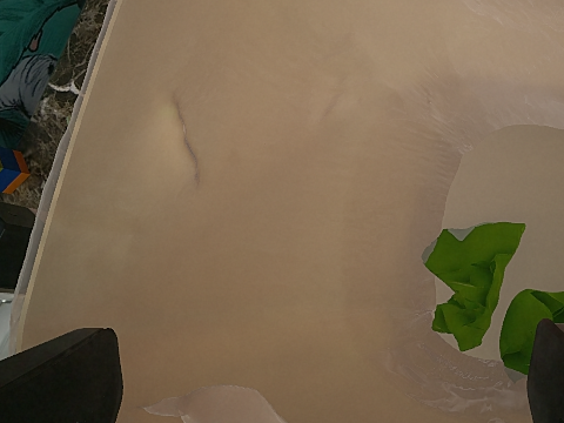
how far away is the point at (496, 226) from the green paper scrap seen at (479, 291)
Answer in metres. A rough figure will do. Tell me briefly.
0.05 meters
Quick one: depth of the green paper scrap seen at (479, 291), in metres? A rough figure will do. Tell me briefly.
Approximately 0.31 meters.
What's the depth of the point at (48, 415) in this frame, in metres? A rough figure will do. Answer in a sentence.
I'd say 0.07 meters.
